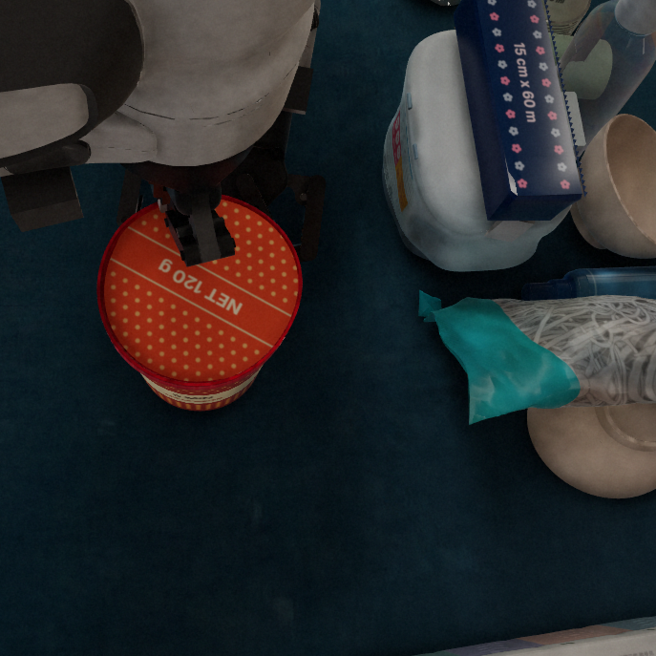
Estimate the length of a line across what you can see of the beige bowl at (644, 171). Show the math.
True size ≈ 10.3 cm
Opposite edges: (604, 125), (648, 258)
Size in pixels = √((648 - 604)² + (258 - 125)²) = 140 px
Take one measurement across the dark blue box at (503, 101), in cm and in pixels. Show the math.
True size ≈ 5.7 cm
Opposite edges: (469, 107), (560, 92)
Size in pixels = √((560 - 469)² + (107 - 92)²) = 92 px
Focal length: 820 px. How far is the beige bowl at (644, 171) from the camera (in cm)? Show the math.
Depth = focal length × true size / size in pixels = 820 × 10.3 / 140 = 60.3 cm
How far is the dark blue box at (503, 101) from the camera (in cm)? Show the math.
Depth = focal length × true size / size in pixels = 820 × 5.7 / 92 = 50.8 cm
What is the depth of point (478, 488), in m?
0.596
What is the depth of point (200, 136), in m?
0.287
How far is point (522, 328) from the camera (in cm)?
53.4
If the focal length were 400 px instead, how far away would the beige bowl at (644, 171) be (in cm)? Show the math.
Depth = focal length × true size / size in pixels = 400 × 10.3 / 140 = 29.4 cm
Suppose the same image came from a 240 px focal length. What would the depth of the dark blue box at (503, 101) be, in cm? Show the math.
Depth = focal length × true size / size in pixels = 240 × 5.7 / 92 = 14.9 cm
